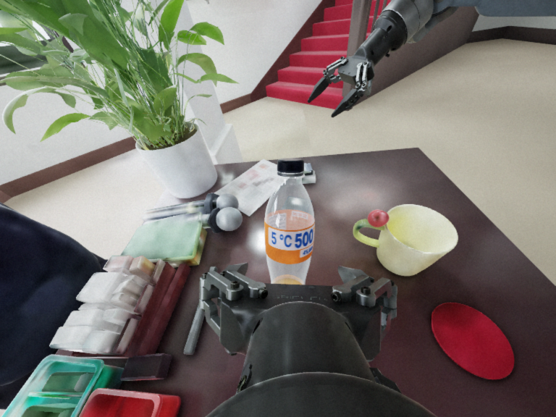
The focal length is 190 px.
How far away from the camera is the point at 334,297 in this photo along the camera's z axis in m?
0.110

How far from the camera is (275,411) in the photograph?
2.9 cm

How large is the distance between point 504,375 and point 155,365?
0.454 meters

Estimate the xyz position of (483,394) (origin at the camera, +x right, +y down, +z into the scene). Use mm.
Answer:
(247, 224, 225)

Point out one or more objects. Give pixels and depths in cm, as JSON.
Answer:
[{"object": "dark red bar", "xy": [154, 318], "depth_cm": 31.0}, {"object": "red round coaster", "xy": [465, 333], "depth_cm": 26.2}, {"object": "clear bottle", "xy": [280, 231], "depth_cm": 21.1}, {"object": "white packet", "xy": [110, 266], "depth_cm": 32.5}, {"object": "pale yellow cup", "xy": [420, 226], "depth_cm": 32.7}, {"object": "potted plant", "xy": [166, 154], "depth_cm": 43.9}]

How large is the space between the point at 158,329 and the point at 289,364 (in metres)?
0.353

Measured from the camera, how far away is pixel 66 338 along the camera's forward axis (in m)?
0.253

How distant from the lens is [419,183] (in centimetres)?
47.5

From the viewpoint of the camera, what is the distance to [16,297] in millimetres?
470

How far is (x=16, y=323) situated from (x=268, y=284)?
769 mm

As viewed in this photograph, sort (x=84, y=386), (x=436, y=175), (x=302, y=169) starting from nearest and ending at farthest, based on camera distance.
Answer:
(x=302, y=169) < (x=84, y=386) < (x=436, y=175)

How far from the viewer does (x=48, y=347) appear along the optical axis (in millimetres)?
532

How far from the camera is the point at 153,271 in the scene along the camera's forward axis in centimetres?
34.3

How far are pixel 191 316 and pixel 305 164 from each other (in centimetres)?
44.0

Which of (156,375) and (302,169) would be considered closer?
(302,169)

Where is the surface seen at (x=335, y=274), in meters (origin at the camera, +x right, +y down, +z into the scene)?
(0.106, 0.121, 0.345)

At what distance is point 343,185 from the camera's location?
505 millimetres

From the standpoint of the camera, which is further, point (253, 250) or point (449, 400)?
point (253, 250)
